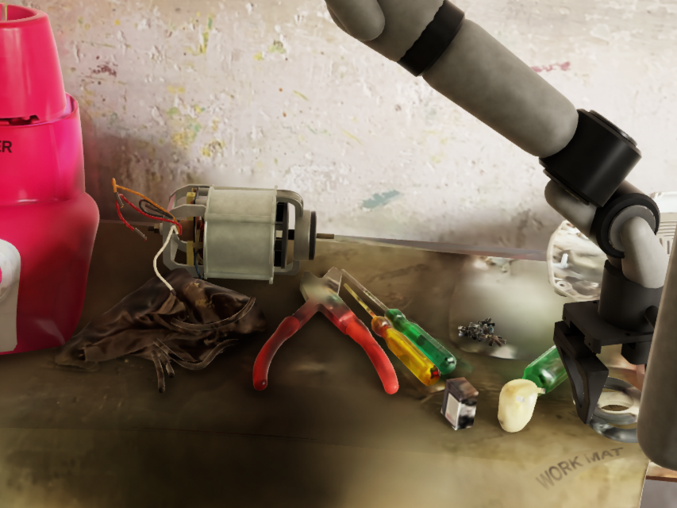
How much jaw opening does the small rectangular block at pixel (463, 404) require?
~32 millimeters
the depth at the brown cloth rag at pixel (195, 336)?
~1027 millimeters
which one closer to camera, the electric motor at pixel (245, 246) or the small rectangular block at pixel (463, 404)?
The small rectangular block
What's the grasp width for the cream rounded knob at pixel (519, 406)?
~34 millimeters
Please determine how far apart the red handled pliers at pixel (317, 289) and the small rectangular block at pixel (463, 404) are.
~247 millimeters
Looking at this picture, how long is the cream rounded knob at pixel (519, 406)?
~50 millimeters
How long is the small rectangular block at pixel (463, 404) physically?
~48 millimeters
